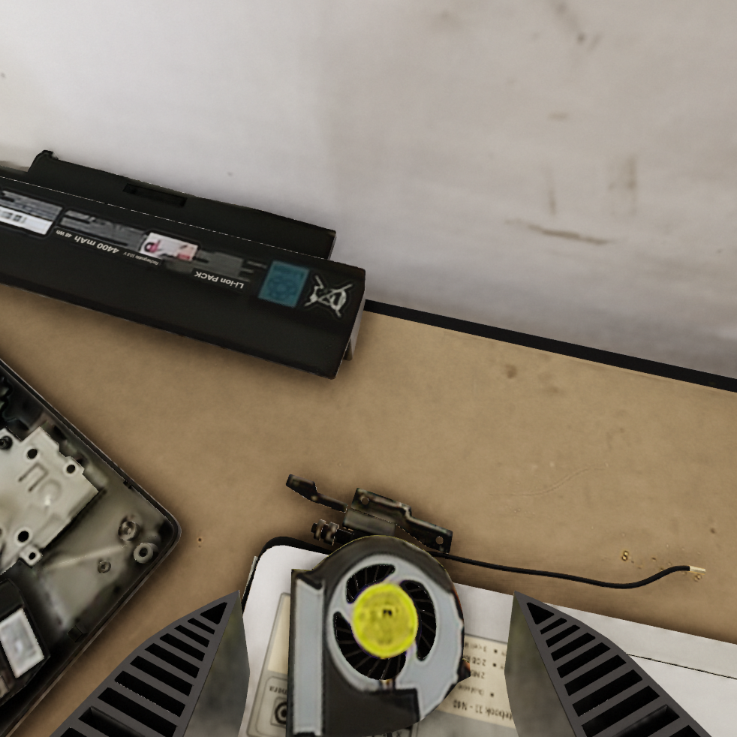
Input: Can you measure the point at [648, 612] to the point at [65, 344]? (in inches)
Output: About 8.8 in
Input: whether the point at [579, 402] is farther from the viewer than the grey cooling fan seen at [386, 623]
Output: Yes
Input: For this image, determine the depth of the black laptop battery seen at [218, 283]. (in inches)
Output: About 6.9 in
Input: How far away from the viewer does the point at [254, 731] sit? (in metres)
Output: About 0.130 m
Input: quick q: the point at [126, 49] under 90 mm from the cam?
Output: No
